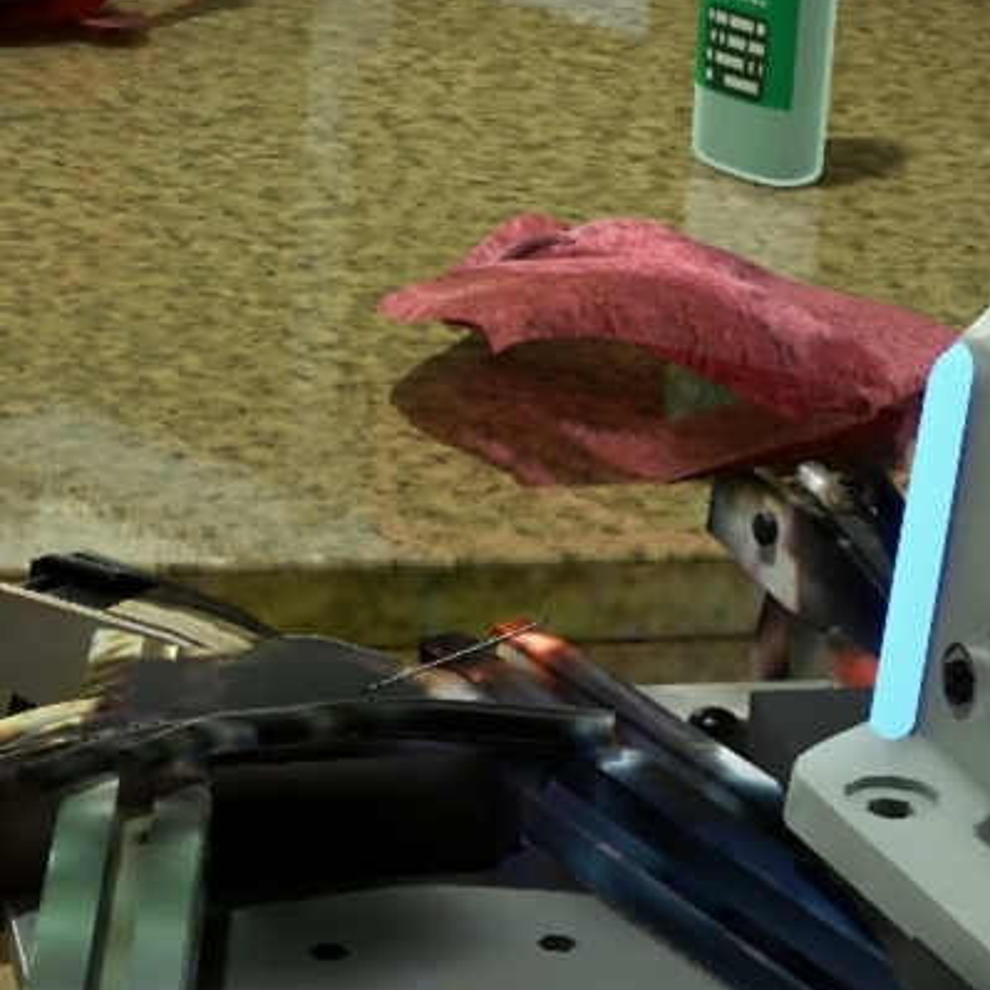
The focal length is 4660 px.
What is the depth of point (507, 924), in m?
0.83
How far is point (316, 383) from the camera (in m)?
1.07
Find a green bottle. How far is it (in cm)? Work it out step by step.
Position in the image: (780, 45)
Endpoints: (699, 10), (836, 21)
Size in pixels = √((836 − 699)² + (21 − 10)²) = 137 px
Actual size ≈ 3.8 cm
Distance from the camera = focal length × actual size ÷ size in pixels = 4660 × 3.8 ÷ 137 = 129.3 cm
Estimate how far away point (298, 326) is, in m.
1.11
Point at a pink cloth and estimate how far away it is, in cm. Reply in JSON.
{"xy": [683, 286], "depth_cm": 104.7}
